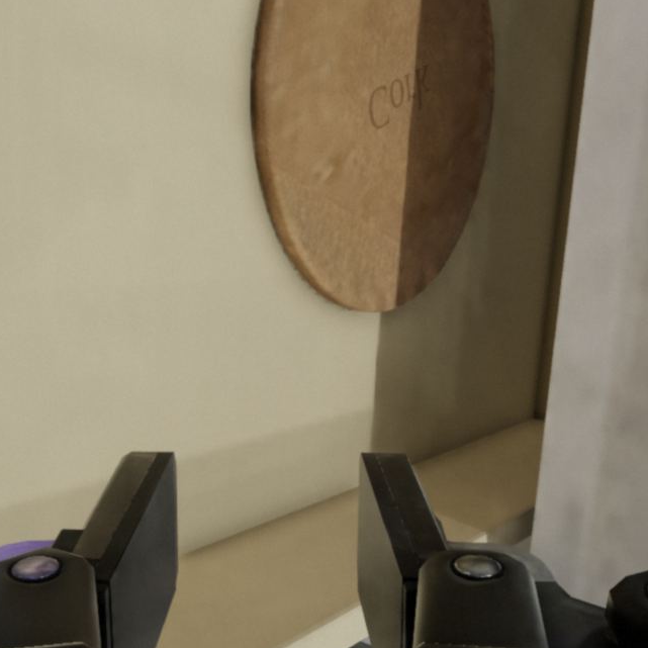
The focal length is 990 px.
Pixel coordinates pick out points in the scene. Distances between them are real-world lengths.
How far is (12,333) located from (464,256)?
0.950 feet

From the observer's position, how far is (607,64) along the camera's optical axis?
0.389 meters

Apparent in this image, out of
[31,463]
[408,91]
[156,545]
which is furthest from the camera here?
[408,91]

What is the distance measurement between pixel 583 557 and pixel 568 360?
0.082 m

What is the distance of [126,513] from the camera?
12.1 centimetres

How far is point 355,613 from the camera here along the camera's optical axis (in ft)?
1.080

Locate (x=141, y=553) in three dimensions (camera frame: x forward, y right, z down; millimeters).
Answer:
(120, -23, 28)

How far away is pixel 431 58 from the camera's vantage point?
447 millimetres

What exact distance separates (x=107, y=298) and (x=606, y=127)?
204 millimetres

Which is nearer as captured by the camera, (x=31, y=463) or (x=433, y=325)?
(x=31, y=463)

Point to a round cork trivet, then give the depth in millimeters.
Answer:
[372, 61], 409 millimeters

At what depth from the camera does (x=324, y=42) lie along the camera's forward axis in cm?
38.0

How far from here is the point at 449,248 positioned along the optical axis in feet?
1.598

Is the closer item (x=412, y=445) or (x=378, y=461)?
(x=378, y=461)

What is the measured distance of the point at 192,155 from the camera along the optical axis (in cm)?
34.1

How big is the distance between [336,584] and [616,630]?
25.8 cm

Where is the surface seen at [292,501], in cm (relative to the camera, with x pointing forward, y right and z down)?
(42.0, -1.3, 7.6)

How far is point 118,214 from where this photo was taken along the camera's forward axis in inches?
12.43
